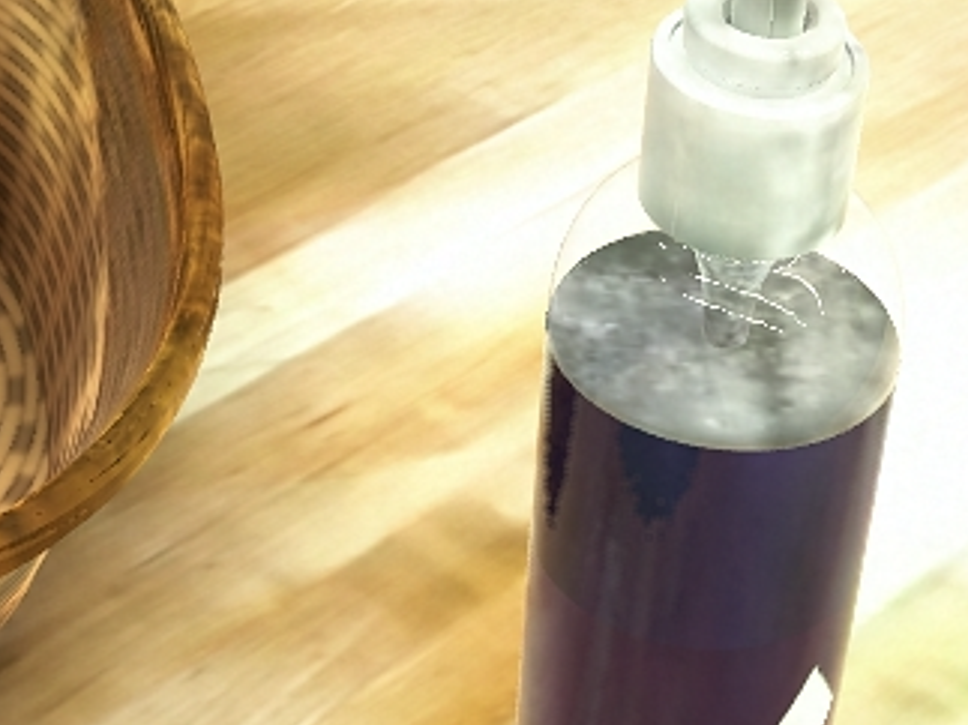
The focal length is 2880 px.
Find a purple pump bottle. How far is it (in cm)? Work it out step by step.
Pixel: (663, 459)
Endpoints: (531, 504), (869, 535)
Size in the image = √((869 − 531)² + (535 − 504)²) = 339 px
True size ≈ 4.7 cm
Distance = focal length × true size ÷ size in the image = 2880 × 4.7 ÷ 339 = 39.9 cm
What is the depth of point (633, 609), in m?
0.394
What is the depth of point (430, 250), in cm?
61.5
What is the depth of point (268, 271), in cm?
60.2
